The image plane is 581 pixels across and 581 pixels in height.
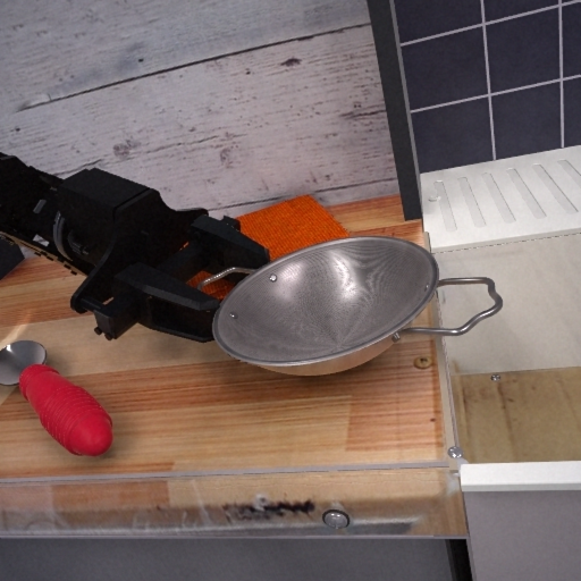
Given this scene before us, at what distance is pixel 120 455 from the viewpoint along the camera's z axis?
9.06 inches

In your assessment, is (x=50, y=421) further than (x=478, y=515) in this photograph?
Yes

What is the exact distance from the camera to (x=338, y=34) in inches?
13.84

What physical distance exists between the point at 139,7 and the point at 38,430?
0.276 m

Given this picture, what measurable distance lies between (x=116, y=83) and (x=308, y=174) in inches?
6.00

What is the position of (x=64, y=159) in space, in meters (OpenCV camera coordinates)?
(-0.179, -0.104, 0.435)

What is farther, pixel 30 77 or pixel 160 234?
pixel 30 77

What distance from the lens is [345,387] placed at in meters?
0.231

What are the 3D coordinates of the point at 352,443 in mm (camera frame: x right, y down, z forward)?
(23, 56, 203)

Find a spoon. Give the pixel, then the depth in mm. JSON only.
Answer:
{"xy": [52, 401], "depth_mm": 240}

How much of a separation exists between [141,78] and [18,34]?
0.302ft

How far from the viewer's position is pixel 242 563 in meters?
0.267

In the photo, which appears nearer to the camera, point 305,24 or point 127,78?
point 305,24

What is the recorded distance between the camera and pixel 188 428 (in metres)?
0.234

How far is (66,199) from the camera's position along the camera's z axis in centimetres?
28.6

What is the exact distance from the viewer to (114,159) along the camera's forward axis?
42.7 cm

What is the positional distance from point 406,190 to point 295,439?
0.632 ft

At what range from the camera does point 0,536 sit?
0.255m

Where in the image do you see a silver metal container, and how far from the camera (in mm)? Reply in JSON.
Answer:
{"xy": [353, 281], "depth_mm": 275}
